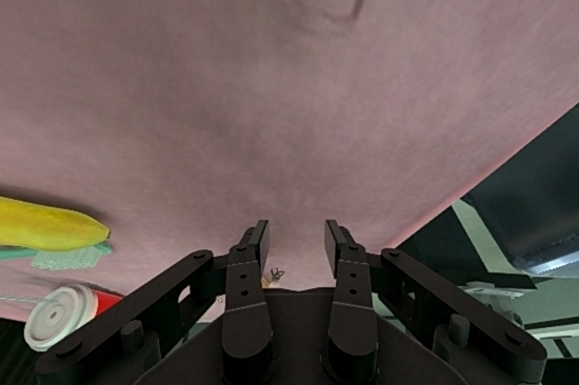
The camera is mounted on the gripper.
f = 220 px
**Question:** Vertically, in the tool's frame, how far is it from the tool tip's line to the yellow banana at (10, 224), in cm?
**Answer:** 0.3 cm up

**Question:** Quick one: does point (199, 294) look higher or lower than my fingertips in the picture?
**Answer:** lower

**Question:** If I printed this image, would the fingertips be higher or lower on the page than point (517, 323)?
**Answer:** higher

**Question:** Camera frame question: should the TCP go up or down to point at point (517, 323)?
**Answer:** down

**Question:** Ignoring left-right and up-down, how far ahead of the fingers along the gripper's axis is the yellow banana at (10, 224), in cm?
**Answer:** 1.8 cm

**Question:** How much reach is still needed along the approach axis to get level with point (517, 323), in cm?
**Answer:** 14.6 cm

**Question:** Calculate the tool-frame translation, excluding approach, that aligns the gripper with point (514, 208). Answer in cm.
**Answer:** 31.9 cm right / 3.8 cm down

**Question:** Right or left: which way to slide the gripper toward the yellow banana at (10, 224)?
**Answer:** left

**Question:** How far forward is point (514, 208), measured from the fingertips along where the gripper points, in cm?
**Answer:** 15.6 cm

